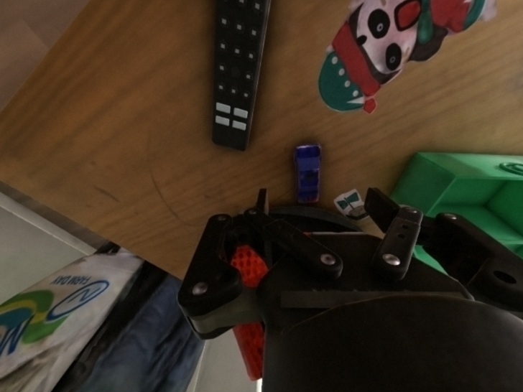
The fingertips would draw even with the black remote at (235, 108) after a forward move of 9 millimetres.
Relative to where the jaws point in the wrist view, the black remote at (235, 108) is 68 millimetres up.
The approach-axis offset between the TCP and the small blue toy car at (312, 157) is 23 millimetres.
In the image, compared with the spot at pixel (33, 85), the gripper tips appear lower.
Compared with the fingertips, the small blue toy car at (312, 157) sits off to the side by 1 millimetre left.
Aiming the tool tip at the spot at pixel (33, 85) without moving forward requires 234 millimetres left and 84 millimetres up.
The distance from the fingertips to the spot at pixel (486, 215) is 230 millimetres.
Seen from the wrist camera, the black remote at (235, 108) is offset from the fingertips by 69 millimetres left.
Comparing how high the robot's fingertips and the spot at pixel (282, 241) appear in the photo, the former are higher.
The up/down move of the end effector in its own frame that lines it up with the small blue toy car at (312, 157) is 26 millimetres up.
